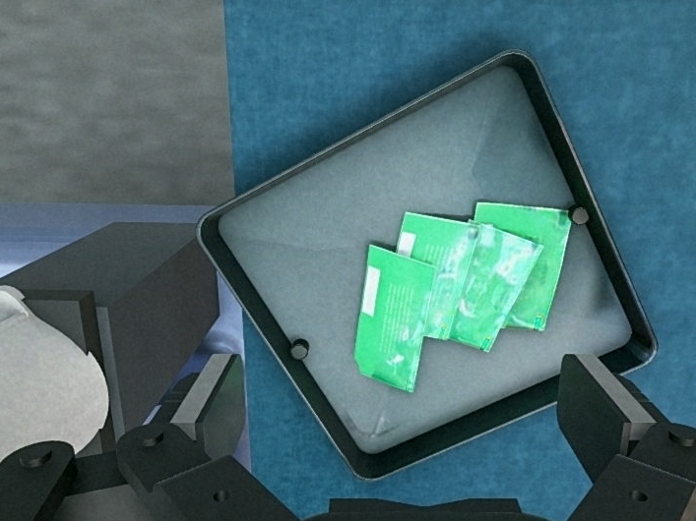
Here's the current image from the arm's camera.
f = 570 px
Does the green sachet at (402, 283) stretch wider than 9.7 centimeters?
a) No
b) Yes
a

What's the depth of the green sachet at (402, 283) in this frame?
a) 45.8 centimeters
b) 21.9 centimeters
c) 5.0 centimeters
d) 10.5 centimeters
a

Tell me how far into the scene the black tray at (435, 146) sits, measured from the camera.
a) 29.0 centimeters
b) 43.4 centimeters
c) 64.9 centimeters
d) 19.4 centimeters
b

